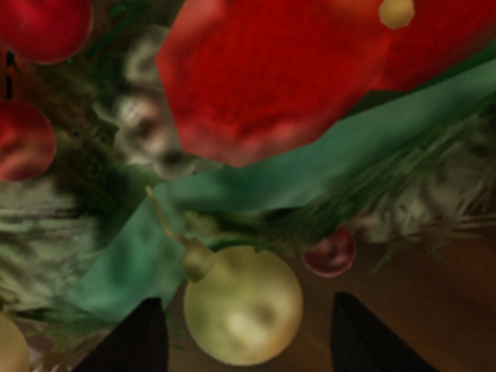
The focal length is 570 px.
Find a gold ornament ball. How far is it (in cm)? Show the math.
Position in the image: (264, 318)
Edges: (235, 246), (250, 365)
Span in pixels = sqrt((250 - 235)**2 + (365 - 246)**2) = 120 px
Actual span ~ 2.3 cm
Depth = focal length * actual span / span in pixels = 570 * 2.3 / 120 = 10.9 cm
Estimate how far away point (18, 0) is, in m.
0.072
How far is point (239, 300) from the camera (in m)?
0.105
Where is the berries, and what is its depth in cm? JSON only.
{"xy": [33, 28], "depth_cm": 7.4}
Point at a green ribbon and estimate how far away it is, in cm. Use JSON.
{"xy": [119, 285], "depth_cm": 10.6}
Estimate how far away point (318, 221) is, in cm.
11.6
